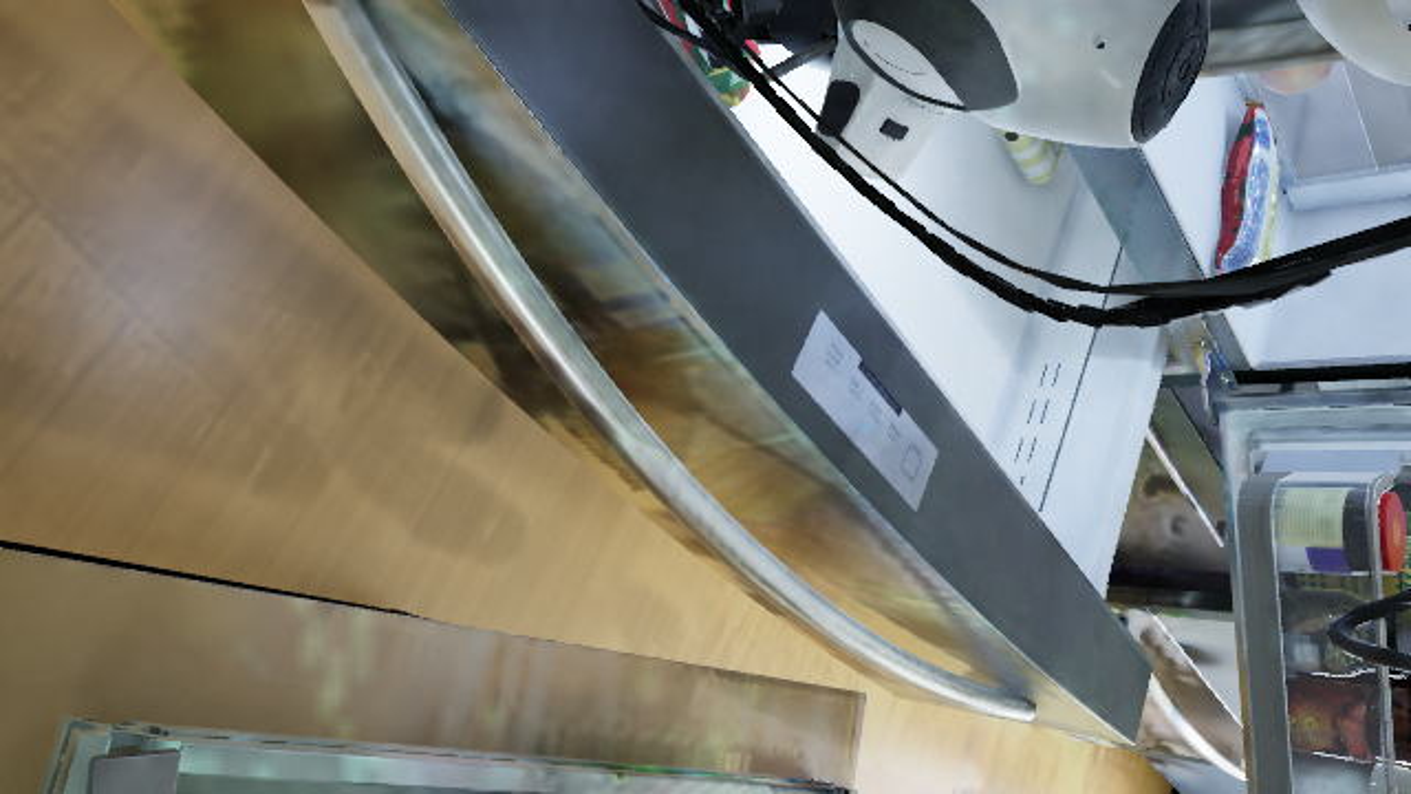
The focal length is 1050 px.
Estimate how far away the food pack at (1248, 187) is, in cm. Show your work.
Actual size ≈ 4.9 cm
Opposite edges: (1221, 185), (1276, 190)
Size in pixels = √((1276 - 1221)² + (190 - 185)²) = 55 px
Depth = focal length · actual size / size in pixels = 1050 · 4.9 / 55 = 93.5 cm
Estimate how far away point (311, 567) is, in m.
1.243
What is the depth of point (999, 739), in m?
2.296
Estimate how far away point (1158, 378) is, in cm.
103.2
